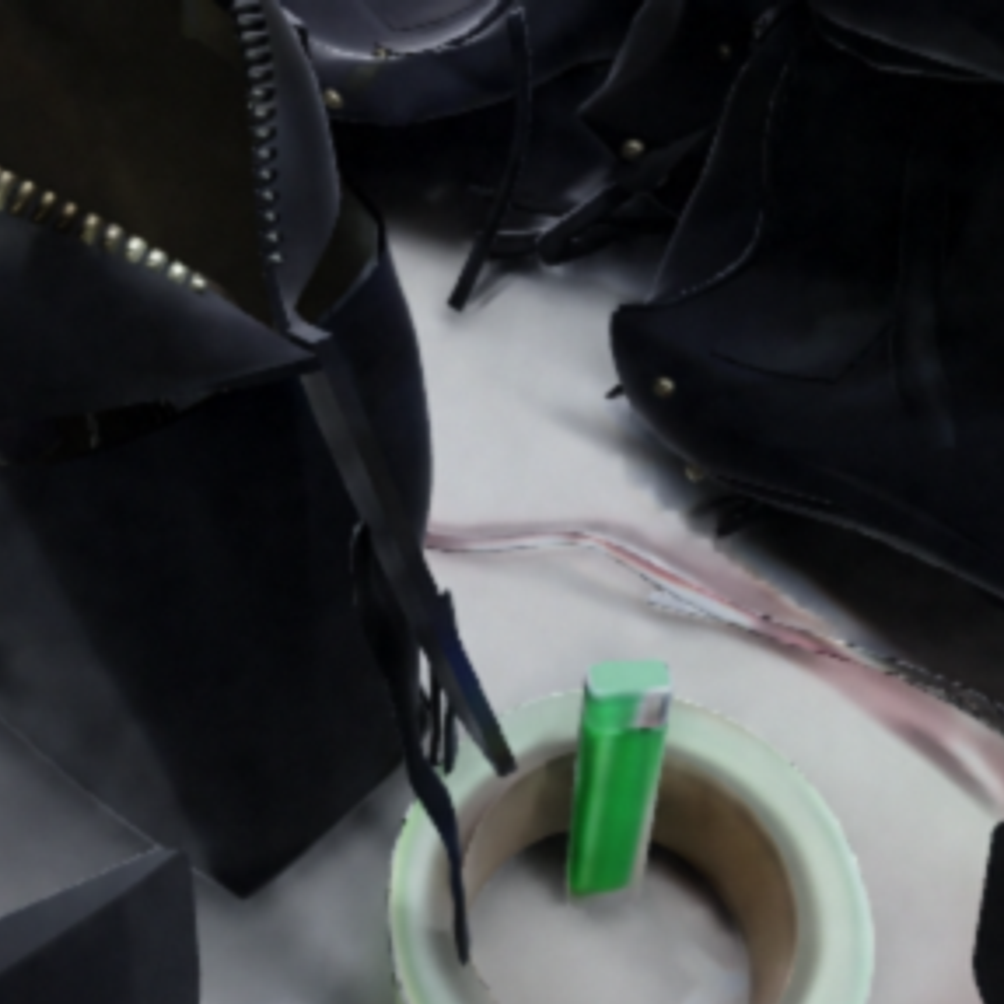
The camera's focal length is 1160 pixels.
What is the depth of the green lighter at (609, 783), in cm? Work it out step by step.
Real size ≈ 2.1 cm
Edge pixels: (573, 779), (657, 790)
Size in the image = √((657 - 573)² + (790 - 779)²) = 85 px
Depth = focal length · real size / size in the image = 1160 · 2.1 / 85 = 28.7 cm
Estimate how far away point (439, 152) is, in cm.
52.2
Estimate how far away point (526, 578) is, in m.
0.386
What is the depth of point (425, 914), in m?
0.267
